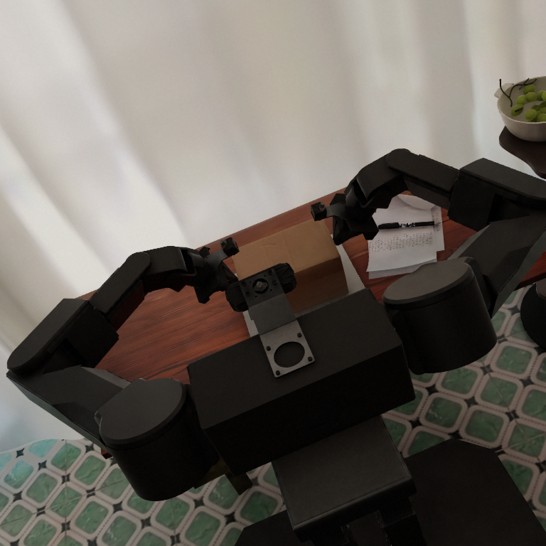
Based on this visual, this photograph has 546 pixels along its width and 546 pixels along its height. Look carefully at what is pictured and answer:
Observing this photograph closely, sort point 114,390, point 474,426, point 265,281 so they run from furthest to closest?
point 474,426 > point 114,390 > point 265,281

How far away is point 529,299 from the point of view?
75.89 inches

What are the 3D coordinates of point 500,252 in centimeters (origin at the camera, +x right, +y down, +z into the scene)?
(32.4, -3.0, 97.0)

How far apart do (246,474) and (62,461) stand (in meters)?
0.621

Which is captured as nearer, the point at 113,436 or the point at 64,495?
the point at 113,436

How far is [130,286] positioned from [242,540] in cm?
59.9

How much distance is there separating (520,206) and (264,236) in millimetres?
721

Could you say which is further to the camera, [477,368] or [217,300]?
[477,368]

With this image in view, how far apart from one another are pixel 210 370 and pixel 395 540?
1.134 feet

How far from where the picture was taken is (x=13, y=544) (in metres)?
1.867

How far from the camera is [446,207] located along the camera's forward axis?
1.242 meters

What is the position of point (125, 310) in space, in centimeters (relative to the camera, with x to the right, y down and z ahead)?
(-27.0, 6.8, 124.6)

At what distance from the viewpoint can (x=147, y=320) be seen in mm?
1592

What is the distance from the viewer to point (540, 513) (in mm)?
1522

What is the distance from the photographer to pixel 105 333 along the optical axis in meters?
1.194

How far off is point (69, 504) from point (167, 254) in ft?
3.236

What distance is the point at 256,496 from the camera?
1755mm

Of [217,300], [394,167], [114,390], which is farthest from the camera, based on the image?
[217,300]

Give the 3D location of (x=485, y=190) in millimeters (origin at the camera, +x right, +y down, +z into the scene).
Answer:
(355, -137, 1137)

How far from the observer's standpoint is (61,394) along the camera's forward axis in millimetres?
1009

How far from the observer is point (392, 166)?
1261 mm

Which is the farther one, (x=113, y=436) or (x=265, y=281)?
(x=265, y=281)

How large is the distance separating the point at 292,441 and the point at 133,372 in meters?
0.703
